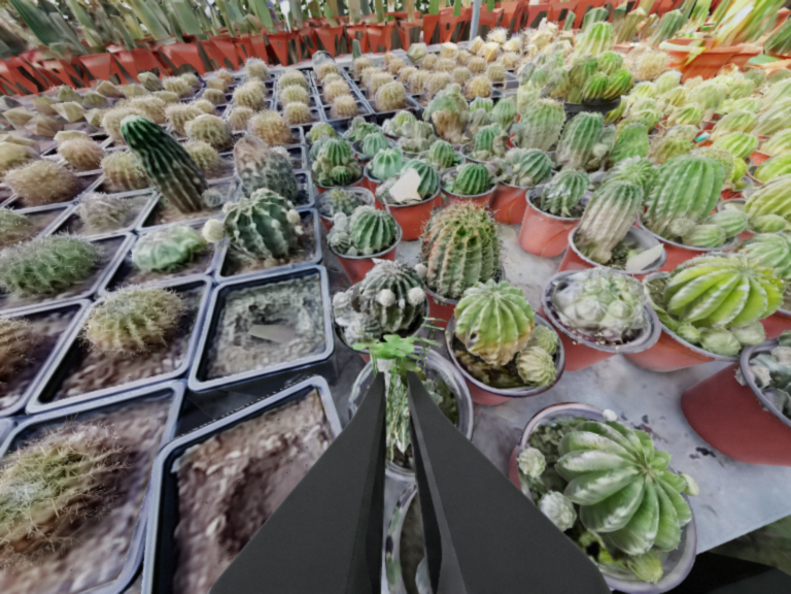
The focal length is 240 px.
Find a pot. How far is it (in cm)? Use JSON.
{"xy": [347, 238], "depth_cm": 36.9}
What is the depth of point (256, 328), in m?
0.291
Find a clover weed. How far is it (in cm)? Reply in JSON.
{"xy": [382, 352], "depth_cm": 8.7}
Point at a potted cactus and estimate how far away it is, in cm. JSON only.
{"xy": [127, 326], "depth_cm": 24.9}
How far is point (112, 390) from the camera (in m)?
0.231
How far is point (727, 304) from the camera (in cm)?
23.7
